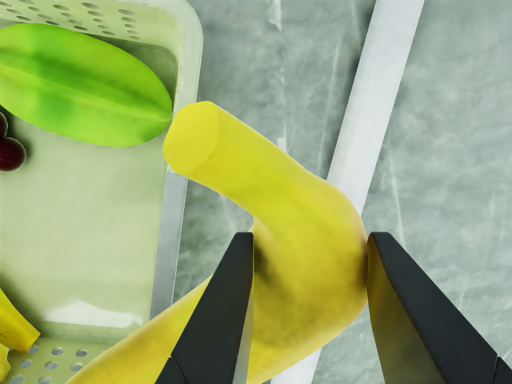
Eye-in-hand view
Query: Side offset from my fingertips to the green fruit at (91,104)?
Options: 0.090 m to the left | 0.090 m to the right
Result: 0.090 m to the left
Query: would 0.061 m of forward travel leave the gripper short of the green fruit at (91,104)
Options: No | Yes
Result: Yes
